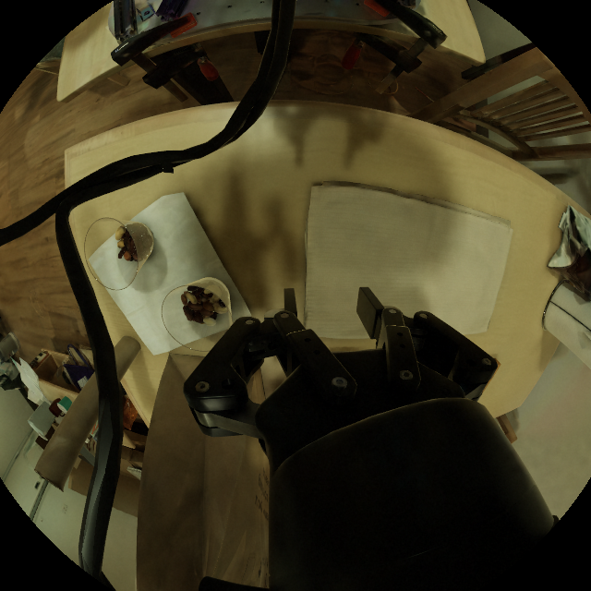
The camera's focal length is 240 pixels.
The distance from the camera to point (267,117) is 22.4 cm.
Point (267,117) lies at a distance from the wooden chair seen at (447,104) of about 47.5 cm.
The camera is separated from the wooden chair seen at (447,104) by 35.2 cm.
The real-world distance between point (73,154) and the brown cardboard tube seen at (84,418) is approximately 37.8 cm.
The brown cardboard tube seen at (84,418) has a depth from the camera of 18.7 cm.
